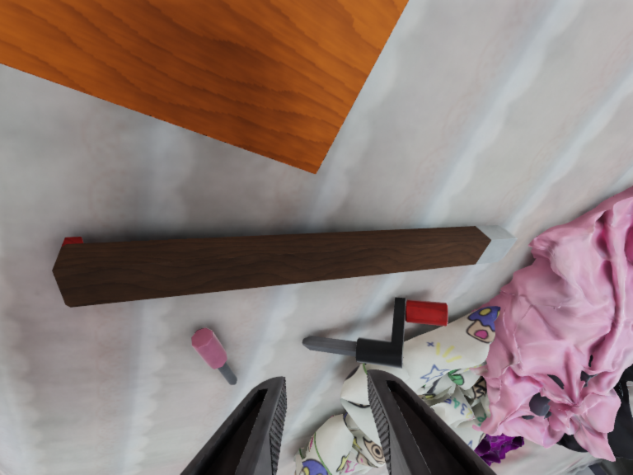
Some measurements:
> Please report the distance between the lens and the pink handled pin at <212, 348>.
195 millimetres
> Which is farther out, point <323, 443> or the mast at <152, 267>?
Point <323, 443>
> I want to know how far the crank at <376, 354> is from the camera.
219 millimetres
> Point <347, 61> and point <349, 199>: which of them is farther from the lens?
Point <349, 199>
